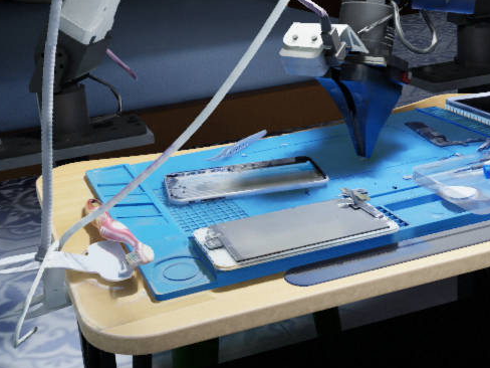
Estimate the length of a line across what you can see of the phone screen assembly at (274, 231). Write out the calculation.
Actual span ≈ 15.2 cm
Edge pixels: (200, 248), (375, 208)
Span in pixels = √((375 − 200)² + (248 − 208)²) = 180 px
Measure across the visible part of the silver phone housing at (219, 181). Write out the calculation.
Actual span ≈ 15.9 cm
Edge pixels: (165, 189), (321, 169)
Span in pixels = √((321 − 165)² + (189 − 169)²) = 157 px
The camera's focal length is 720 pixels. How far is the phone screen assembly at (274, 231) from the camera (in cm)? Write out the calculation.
Depth = focal length × actual span ÷ span in pixels = 720 × 15.2 ÷ 180 = 60.8 cm
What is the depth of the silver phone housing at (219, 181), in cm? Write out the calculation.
Depth = focal length × actual span ÷ span in pixels = 720 × 15.9 ÷ 157 = 72.9 cm
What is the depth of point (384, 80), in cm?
71.7
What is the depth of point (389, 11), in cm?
71.1
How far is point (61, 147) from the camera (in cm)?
89.9
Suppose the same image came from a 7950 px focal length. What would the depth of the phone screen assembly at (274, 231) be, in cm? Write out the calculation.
Depth = focal length × actual span ÷ span in pixels = 7950 × 15.2 ÷ 180 = 671.3 cm
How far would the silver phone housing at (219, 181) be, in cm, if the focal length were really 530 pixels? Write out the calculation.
Depth = focal length × actual span ÷ span in pixels = 530 × 15.9 ÷ 157 = 53.7 cm
